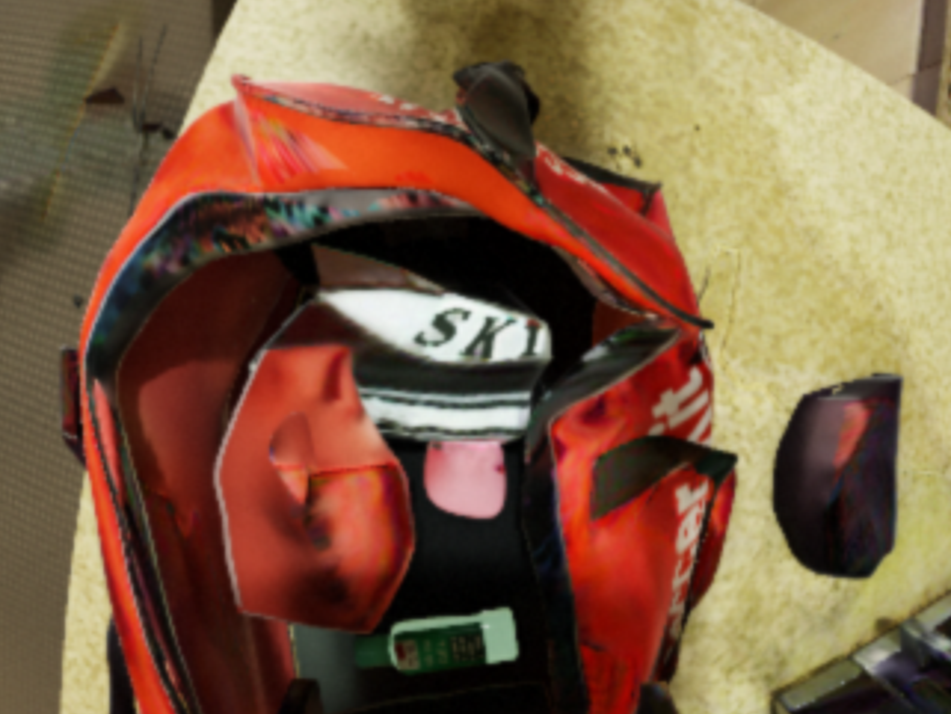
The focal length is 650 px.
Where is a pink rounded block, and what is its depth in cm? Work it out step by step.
Position in the image: (460, 493)
Edge pixels: (423, 479), (505, 479)
Size in pixels = 505 - 423 = 82 px
Actual size: about 4.4 cm
Distance from the camera = focal length * actual size / size in pixels = 650 * 4.4 / 82 = 34.9 cm
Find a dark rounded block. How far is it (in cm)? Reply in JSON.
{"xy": [851, 431], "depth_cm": 41.7}
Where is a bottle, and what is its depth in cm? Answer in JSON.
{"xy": [475, 635], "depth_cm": 42.9}
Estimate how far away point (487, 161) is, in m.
0.194
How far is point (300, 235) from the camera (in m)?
0.219
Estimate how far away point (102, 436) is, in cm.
23.0
